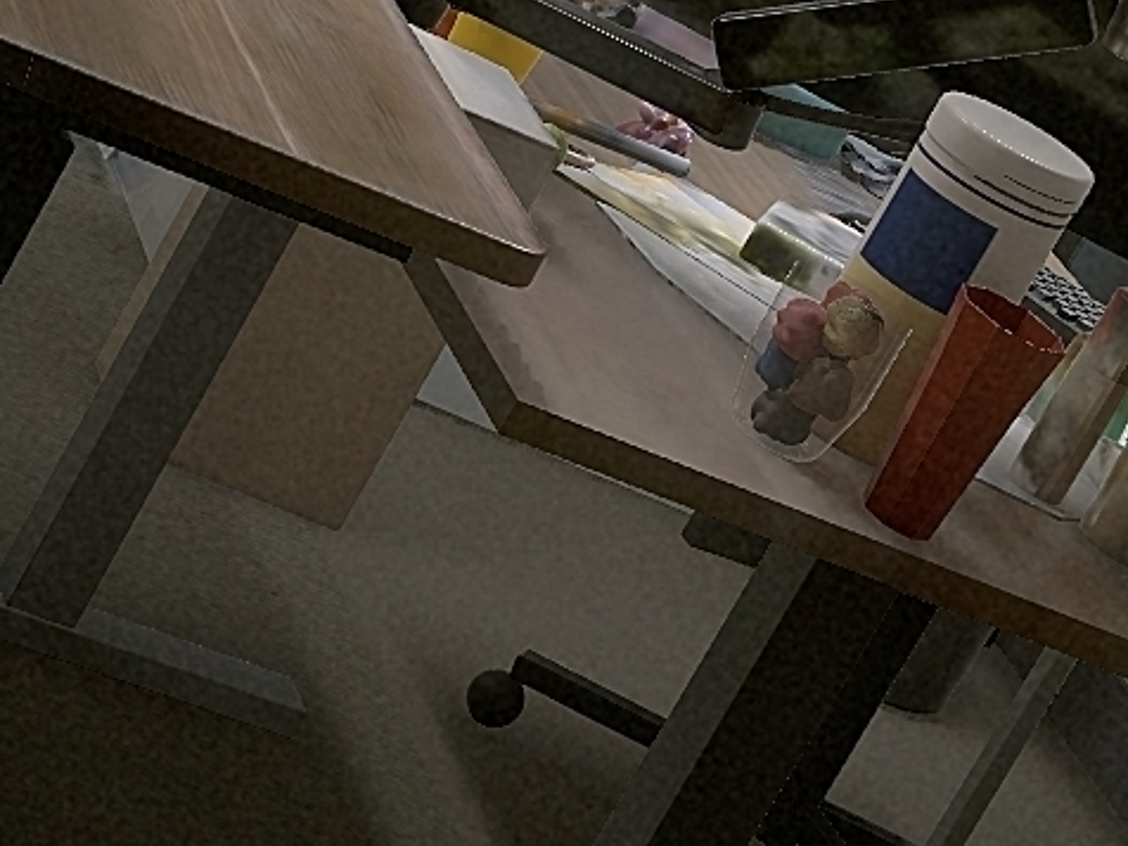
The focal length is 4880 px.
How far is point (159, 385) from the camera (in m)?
4.17
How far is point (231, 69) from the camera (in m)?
2.87
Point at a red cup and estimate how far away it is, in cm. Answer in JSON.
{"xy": [991, 342], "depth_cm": 299.9}
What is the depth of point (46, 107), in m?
2.77
